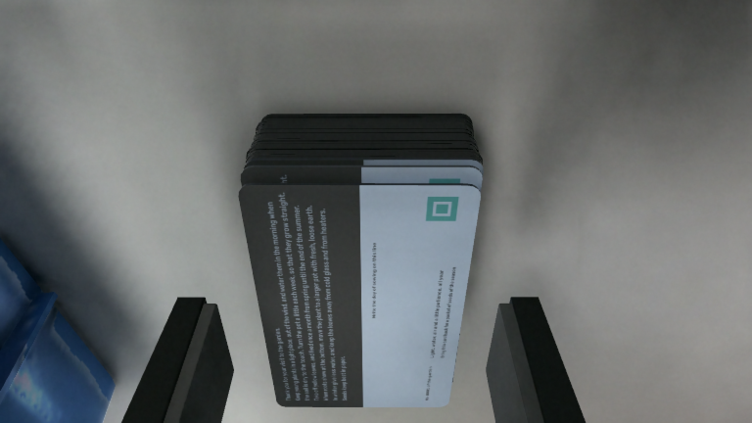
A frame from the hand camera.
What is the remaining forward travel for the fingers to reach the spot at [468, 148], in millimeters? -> I'd say 17 mm.
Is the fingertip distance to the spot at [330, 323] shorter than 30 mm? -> yes
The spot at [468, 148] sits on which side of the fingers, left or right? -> Right!
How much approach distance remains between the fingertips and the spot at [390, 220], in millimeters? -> Approximately 7 mm.
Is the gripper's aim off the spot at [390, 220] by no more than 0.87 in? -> no
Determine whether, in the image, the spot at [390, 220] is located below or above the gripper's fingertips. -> The spot at [390, 220] appears above the gripper's fingertips in the image.
